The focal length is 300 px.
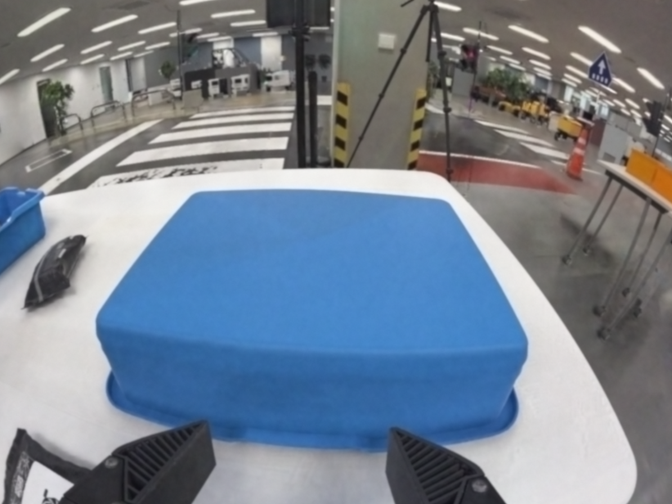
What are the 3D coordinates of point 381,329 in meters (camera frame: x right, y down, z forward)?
(0.024, 0.040, 0.150)

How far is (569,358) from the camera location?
0.700ft

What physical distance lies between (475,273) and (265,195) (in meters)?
0.196

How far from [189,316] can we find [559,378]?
29.8 centimetres

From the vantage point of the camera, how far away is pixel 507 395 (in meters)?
0.158

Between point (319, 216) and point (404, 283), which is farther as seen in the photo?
point (319, 216)

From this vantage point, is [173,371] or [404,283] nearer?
[173,371]

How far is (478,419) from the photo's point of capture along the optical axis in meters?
0.164

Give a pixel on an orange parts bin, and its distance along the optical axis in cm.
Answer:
[659, 185], 85.6 cm

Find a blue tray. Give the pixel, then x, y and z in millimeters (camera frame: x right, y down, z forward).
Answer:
(286, 337), at (-25, 43, 143)

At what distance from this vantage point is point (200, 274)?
0.177 meters

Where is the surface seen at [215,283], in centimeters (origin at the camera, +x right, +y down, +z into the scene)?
(-7.4, 1.9, 17.1)

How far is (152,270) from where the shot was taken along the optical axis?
17.8 centimetres

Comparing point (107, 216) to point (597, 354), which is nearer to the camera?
point (107, 216)

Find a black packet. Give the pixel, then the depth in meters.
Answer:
(60, 265), 0.238 meters

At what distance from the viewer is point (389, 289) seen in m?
0.175

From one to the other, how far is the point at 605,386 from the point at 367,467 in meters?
1.500

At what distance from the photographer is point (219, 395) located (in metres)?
0.150

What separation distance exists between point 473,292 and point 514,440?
121 millimetres

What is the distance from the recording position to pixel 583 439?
0.479ft
